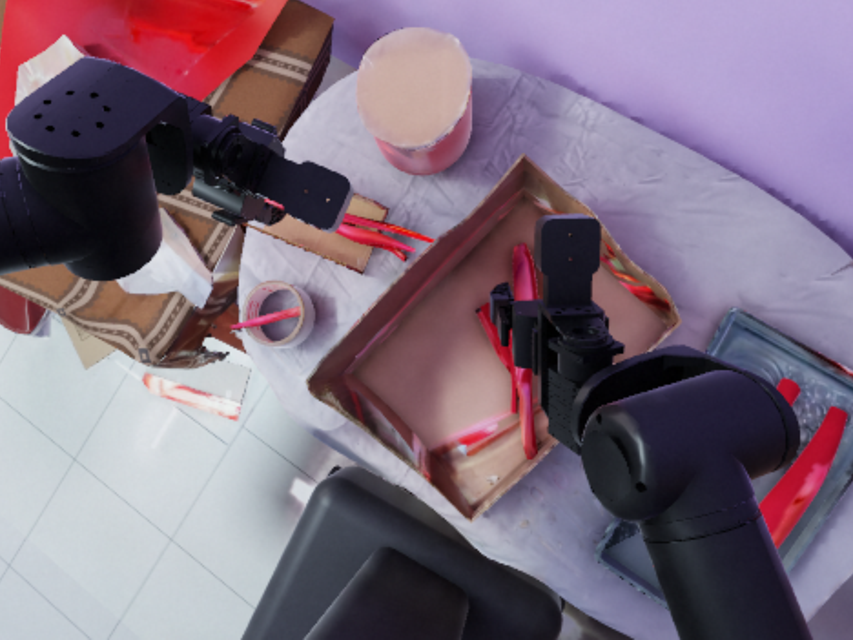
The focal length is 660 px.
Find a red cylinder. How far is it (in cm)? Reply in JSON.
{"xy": [429, 72], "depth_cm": 74.1}
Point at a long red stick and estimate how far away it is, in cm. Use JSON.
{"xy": [524, 374], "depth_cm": 77.7}
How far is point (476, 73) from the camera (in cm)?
84.0
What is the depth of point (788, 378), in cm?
72.8
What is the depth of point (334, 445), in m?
0.864
